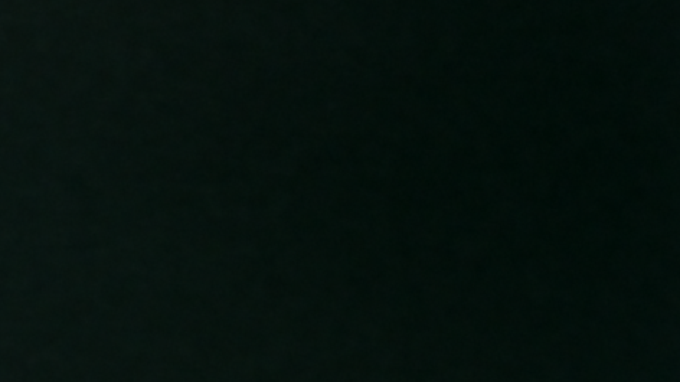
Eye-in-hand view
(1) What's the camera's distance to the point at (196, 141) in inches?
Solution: About 8 inches
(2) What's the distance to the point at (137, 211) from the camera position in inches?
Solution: About 8 inches
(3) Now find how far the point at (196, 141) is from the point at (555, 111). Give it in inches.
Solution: About 2 inches
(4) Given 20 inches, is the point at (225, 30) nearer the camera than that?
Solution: Yes
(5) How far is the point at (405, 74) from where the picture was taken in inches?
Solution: About 8 inches
